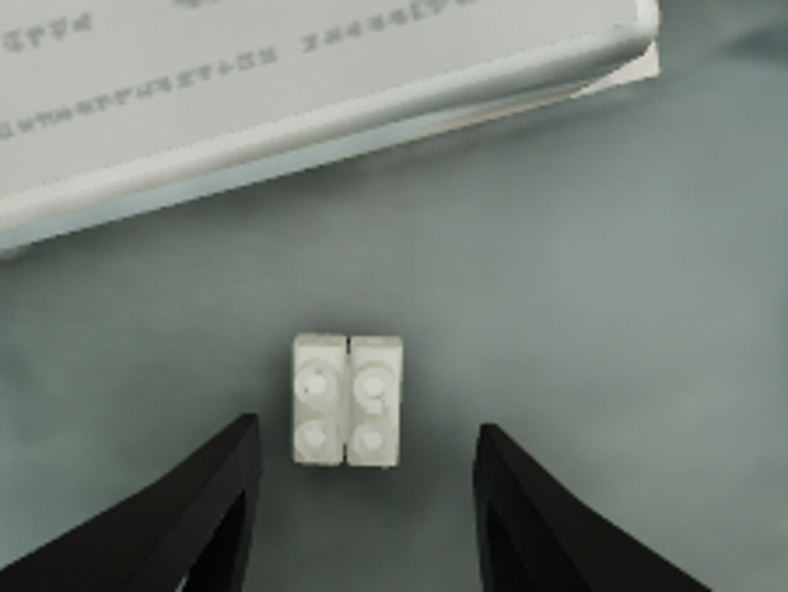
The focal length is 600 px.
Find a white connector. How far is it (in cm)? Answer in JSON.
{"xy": [358, 418], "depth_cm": 11.4}
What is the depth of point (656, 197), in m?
0.114
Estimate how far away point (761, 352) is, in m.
0.119
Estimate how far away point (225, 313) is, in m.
0.123
